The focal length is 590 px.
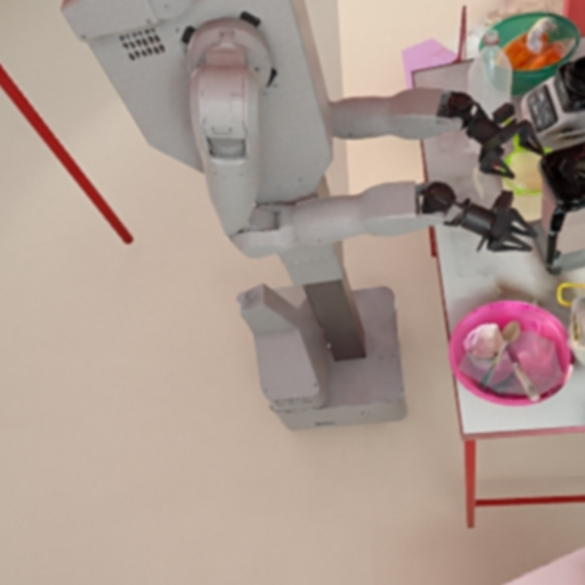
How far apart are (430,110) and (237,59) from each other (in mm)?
574

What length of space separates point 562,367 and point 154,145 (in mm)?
974

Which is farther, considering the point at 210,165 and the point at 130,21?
the point at 210,165

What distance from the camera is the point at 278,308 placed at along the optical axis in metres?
1.97

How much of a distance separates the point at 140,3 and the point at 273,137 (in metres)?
0.38

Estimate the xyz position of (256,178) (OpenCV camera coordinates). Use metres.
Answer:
(-0.074, -0.230, 1.210)

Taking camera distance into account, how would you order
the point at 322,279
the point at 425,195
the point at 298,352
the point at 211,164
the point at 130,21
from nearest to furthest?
the point at 130,21 < the point at 211,164 < the point at 425,195 < the point at 322,279 < the point at 298,352

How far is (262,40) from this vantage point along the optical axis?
3.554 feet

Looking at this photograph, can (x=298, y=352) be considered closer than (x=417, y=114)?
No

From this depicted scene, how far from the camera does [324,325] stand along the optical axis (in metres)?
1.98

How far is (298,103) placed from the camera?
3.975 ft

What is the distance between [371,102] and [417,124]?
133mm

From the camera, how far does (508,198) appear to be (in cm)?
117.2

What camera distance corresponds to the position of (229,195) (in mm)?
1212

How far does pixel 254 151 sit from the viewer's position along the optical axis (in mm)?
1115

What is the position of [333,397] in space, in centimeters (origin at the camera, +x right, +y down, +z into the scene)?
(15.0, 38.3, 211.4)

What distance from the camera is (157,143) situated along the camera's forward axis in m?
1.30
